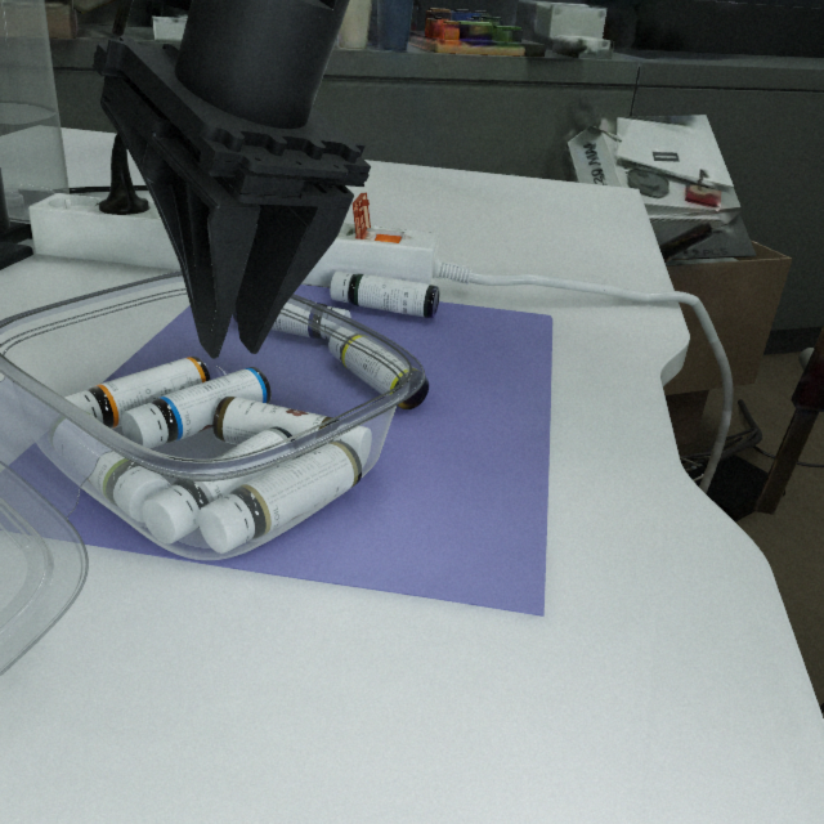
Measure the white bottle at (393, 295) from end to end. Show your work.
Actual size ≈ 6.6 cm
Edges: (349, 288), (438, 302)
Apparent size = √((438 - 349)² + (302 - 288)²) = 90 px
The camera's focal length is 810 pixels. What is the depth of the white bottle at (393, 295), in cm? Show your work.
Distance from the camera = focal length × actual size / apparent size = 810 × 6.6 / 90 = 59.4 cm
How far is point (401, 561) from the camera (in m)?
0.349
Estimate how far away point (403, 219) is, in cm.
82.0
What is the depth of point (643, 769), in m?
0.268
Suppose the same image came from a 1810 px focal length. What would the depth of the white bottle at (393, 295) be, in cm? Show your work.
Distance from the camera = focal length × actual size / apparent size = 1810 × 6.6 / 90 = 132.7 cm
